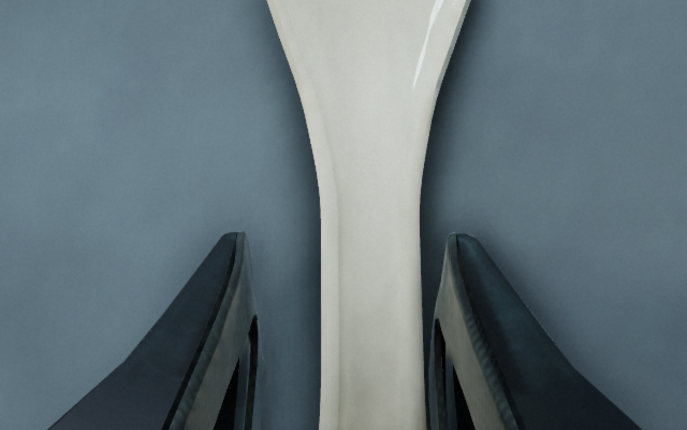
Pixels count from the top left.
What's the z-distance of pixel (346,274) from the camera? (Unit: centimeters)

Approximately 11 centimeters.

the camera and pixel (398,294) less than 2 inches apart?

Nope.

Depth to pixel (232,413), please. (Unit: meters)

Approximately 0.10 meters.

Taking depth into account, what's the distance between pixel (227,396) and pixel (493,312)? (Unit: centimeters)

Approximately 4 centimeters.

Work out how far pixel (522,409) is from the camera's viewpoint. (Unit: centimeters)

Approximately 7 centimeters.

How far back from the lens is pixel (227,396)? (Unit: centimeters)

Approximately 10 centimeters.

